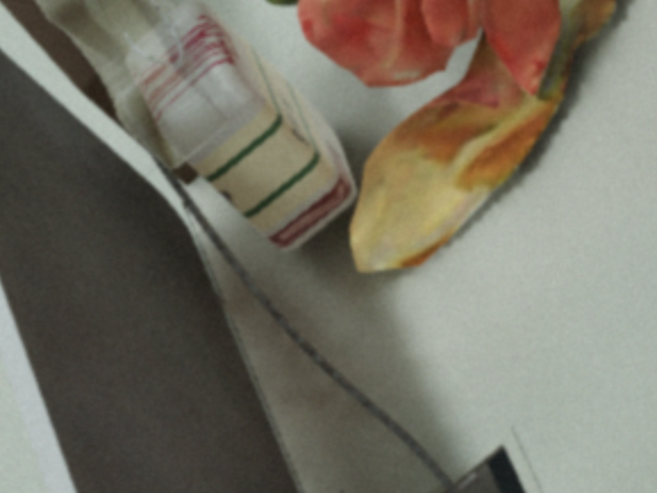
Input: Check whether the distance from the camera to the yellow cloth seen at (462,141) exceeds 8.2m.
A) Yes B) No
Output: B
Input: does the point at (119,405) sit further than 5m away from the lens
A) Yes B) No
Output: B
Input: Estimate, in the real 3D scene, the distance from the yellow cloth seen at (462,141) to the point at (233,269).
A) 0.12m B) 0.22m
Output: B
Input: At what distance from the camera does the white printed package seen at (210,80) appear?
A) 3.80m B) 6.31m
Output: A
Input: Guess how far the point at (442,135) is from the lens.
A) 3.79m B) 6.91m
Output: A
